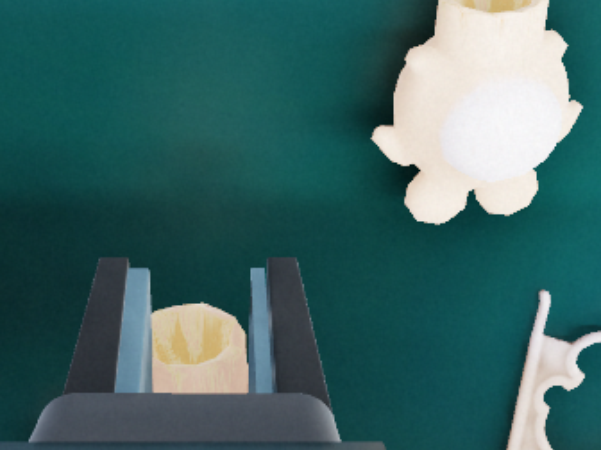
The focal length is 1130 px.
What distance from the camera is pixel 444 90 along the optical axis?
18.8 centimetres

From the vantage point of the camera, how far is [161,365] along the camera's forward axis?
166 millimetres

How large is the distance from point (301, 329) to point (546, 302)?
0.338 feet

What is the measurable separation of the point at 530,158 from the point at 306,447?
122mm

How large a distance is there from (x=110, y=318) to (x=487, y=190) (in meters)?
0.087

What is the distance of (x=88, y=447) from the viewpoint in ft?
0.241

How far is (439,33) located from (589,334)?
0.085 meters

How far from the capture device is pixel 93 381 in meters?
0.137

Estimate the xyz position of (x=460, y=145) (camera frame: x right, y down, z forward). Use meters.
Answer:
(0.026, -0.013, 0.187)

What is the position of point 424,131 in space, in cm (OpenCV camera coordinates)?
(2.1, -1.6, 19.2)

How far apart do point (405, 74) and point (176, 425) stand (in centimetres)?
12.2

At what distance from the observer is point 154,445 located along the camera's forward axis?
0.074 meters

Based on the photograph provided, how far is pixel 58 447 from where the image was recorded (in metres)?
0.073

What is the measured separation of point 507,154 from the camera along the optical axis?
0.186 m

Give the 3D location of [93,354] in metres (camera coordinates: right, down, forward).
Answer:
(-0.026, 0.017, 0.142)

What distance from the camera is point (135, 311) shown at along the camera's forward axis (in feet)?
0.495

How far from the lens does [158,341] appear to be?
0.579 feet
